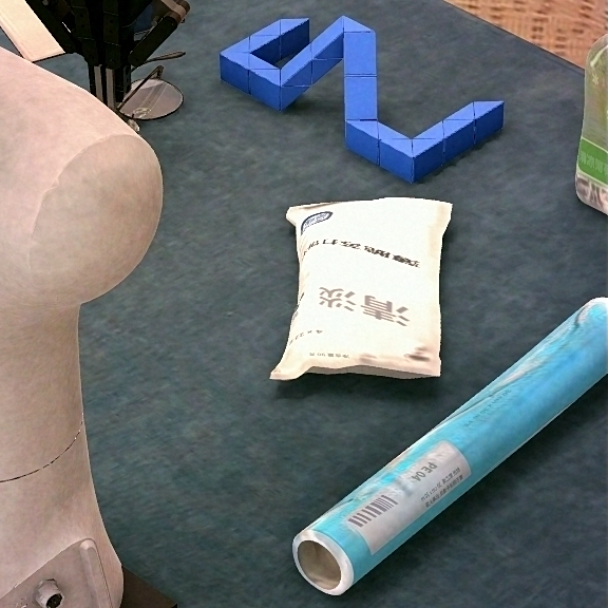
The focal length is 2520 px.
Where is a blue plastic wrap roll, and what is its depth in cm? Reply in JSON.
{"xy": [320, 557], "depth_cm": 153.6}
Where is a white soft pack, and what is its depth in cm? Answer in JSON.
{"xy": [374, 316], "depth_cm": 168.4}
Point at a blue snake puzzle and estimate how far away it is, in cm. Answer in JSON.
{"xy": [360, 65], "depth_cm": 187.7}
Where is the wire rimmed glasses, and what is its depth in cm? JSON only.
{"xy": [152, 98], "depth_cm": 194.6}
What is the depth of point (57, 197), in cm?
122.1
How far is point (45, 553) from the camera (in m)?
1.427
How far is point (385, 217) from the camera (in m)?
1.775
